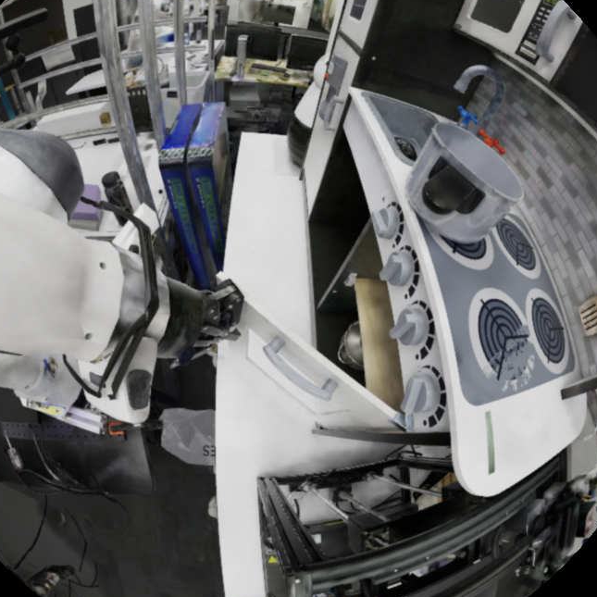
Question: Tell me the depth offset from the grey pot near <469, 201> to the point at <134, 511>.
Answer: ~802 millimeters

Question: Tell me the depth offset from the point at <288, 457> to the point at <205, 367>.
Answer: ~877 millimeters

Question: Estimate the distance between the camera and the point at <289, 372>.
Answer: ~296 millimeters

Question: i need the depth for the point at <466, 289>
Answer: ~241 millimeters

Question: Please determine how far apart the grey pot near <469, 201> and the point at <205, 367> are.
Answer: ~1522 millimeters

Question: Order the point at <182, 276> and the point at <260, 149> by distance to the camera: which is closest?
Answer: the point at <260, 149>

